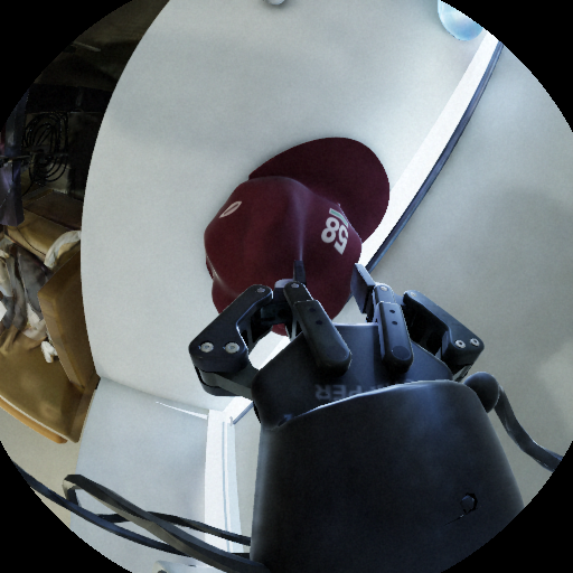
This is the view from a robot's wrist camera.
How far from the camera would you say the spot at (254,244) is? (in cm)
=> That's 19.3 centimetres.
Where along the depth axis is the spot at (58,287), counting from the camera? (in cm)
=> 43.1 centimetres.
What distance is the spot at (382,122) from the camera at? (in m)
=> The spot at (382,122) sits about 0.206 metres away.
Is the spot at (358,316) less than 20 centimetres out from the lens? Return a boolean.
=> False
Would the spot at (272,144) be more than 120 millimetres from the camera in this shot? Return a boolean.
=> True
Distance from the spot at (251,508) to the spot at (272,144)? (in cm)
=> About 65.3 centimetres.
